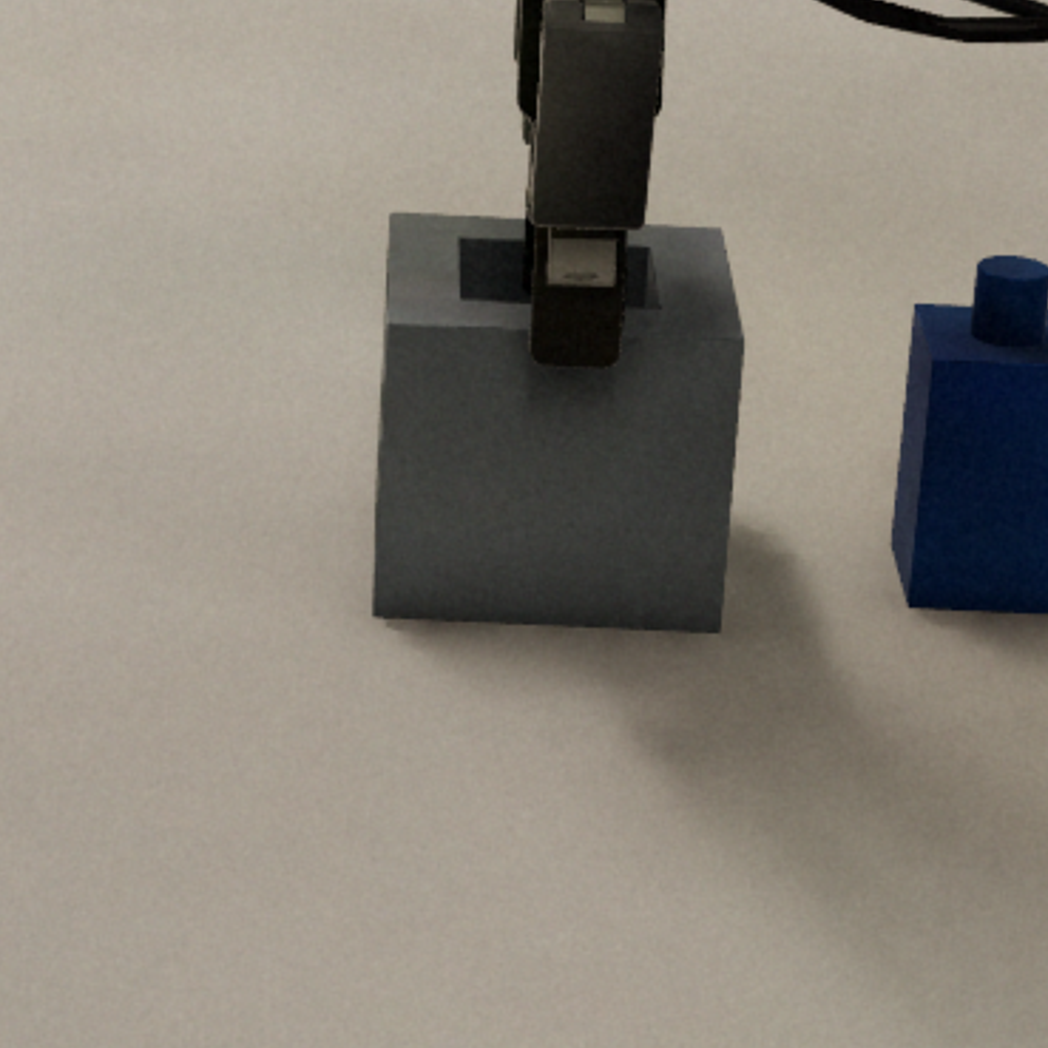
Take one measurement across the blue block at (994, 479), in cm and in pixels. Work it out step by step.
Real span: about 9.3 cm
Edge pixels: (982, 610), (1016, 255)
Span in pixels = sqrt((1016 - 982)^2 + (610 - 255)^2) = 357 px
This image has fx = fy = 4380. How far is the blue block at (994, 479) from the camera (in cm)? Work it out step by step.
Depth = focal length * real span / span in pixels = 4380 * 9.3 / 357 = 114.1 cm
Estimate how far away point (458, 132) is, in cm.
152.6
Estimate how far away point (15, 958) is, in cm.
94.4
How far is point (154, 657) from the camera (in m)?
1.096
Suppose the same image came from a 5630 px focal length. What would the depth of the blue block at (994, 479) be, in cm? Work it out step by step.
Depth = focal length * real span / span in pixels = 5630 * 9.3 / 357 = 146.7 cm
